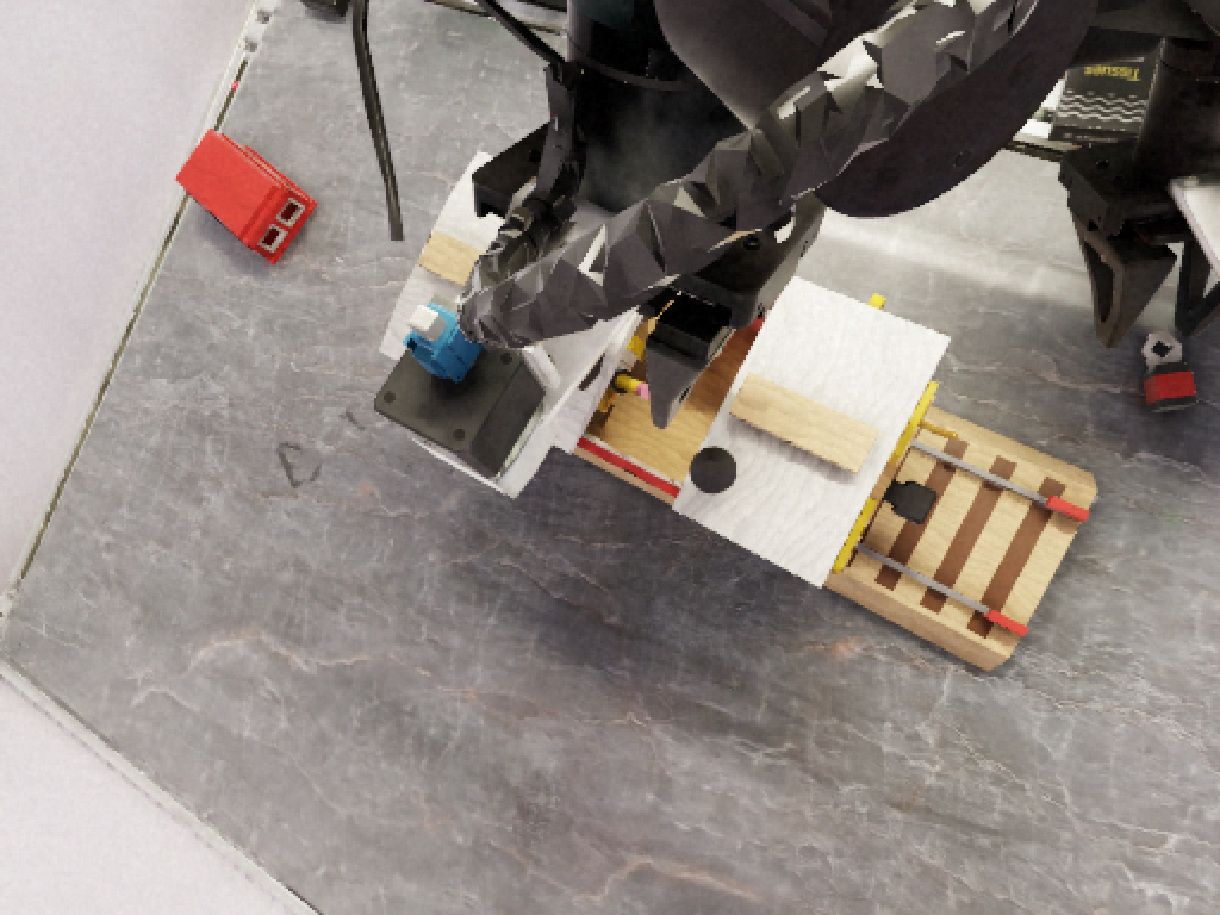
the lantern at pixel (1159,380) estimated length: 0.048 m.
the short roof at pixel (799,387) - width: 0.074 m.
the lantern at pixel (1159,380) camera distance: 0.423 m.
